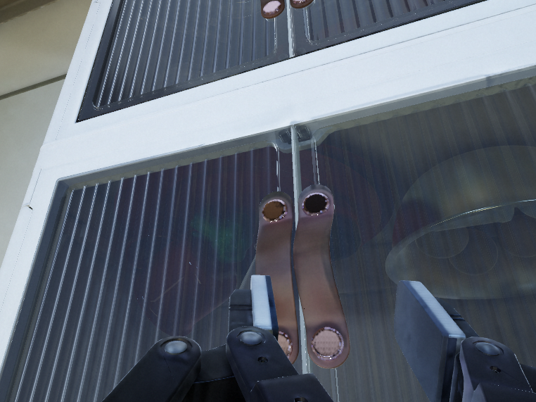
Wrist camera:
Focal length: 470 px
1. Distance between end-effector fingertips and point (532, 47)?
a) 0.203 meters
b) 0.427 meters
c) 0.096 meters
a)
